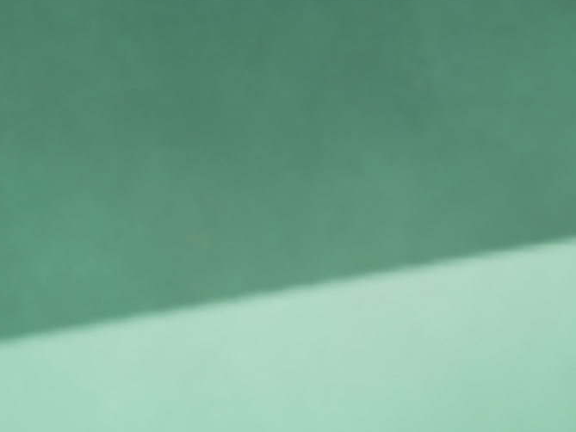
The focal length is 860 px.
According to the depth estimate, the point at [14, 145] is 90.0 centimeters from the camera.
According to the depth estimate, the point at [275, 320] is 88.4 centimeters from the camera.
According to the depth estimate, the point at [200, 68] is 91.0 centimeters from the camera.
